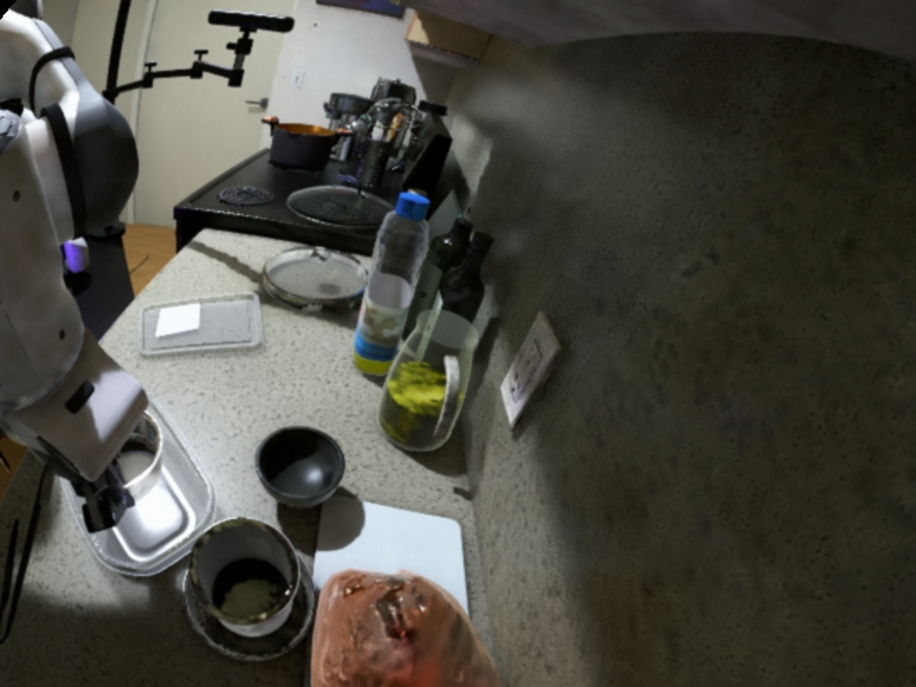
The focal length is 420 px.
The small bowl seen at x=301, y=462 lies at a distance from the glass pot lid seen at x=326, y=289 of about 39.9 cm.
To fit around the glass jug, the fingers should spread 10.1 cm.
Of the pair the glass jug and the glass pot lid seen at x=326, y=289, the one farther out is the glass pot lid.
